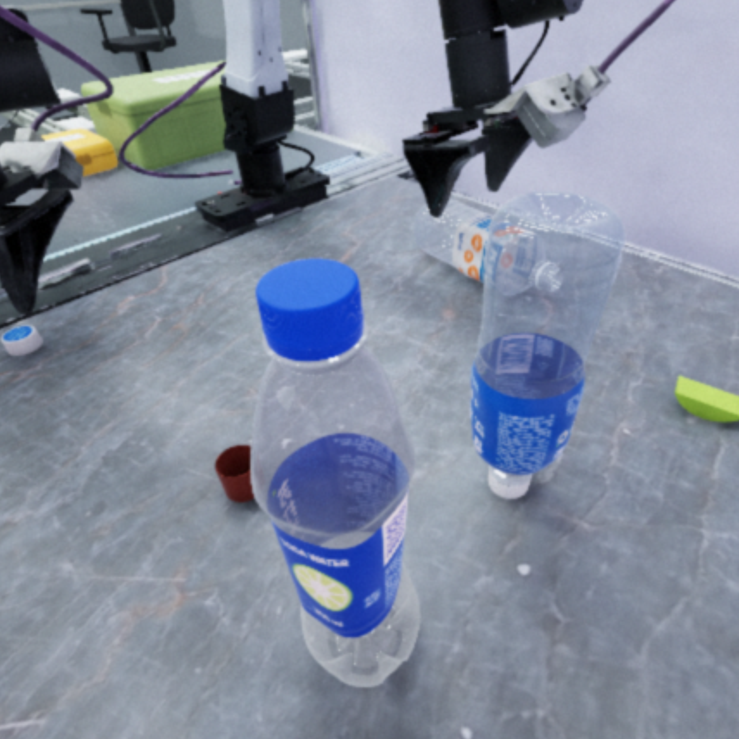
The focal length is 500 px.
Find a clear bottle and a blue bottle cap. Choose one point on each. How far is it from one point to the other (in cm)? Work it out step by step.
Clear bottle: at (530, 361), depth ≈ 26.1 cm
Blue bottle cap: at (304, 296), depth ≈ 13.8 cm
Offset in the image plane ≈ 9.4 cm
Depth offset = 26.1 - 13.8 = 12.3 cm
Straight-line distance = √(offset in the image plane² + depth offset²) = √(9.4² + 12.3²) = 15.5 cm
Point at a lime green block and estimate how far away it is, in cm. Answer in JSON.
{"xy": [701, 401], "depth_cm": 41.4}
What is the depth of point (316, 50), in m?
0.960
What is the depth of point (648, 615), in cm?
30.0
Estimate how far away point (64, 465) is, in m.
0.389
